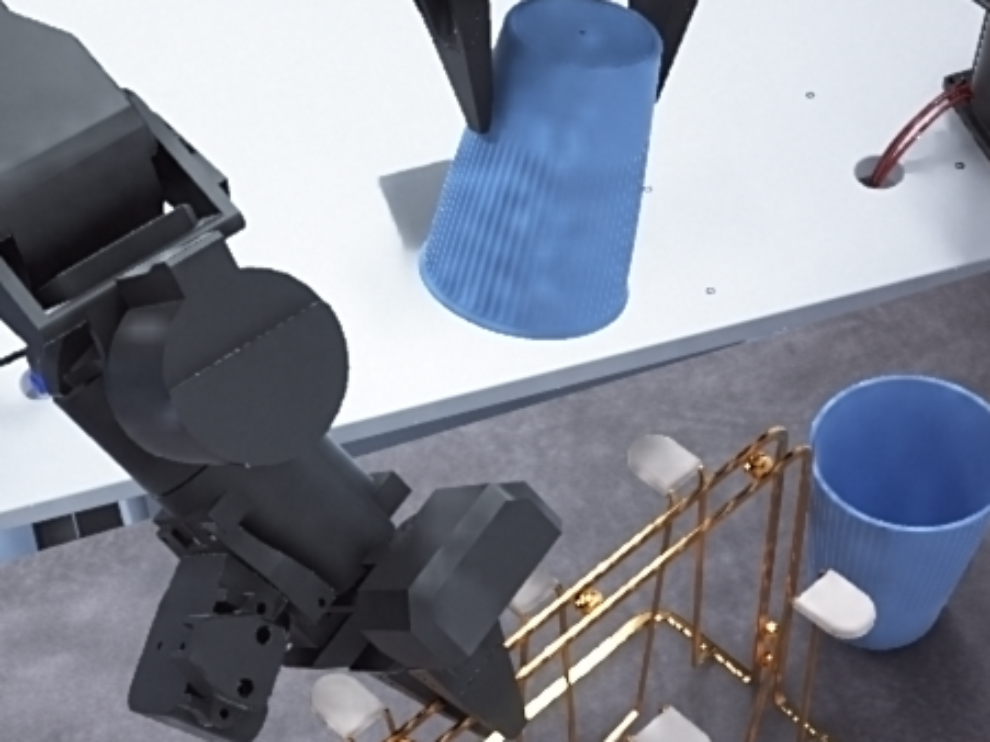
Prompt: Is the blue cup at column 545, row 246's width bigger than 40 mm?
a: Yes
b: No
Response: a: Yes

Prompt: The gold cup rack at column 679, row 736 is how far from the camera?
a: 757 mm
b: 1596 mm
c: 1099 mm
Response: a: 757 mm

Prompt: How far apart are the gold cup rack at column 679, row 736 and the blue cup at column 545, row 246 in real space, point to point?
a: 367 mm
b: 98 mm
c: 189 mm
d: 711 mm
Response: c: 189 mm

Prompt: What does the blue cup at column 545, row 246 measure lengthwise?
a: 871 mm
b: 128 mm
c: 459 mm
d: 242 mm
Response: b: 128 mm

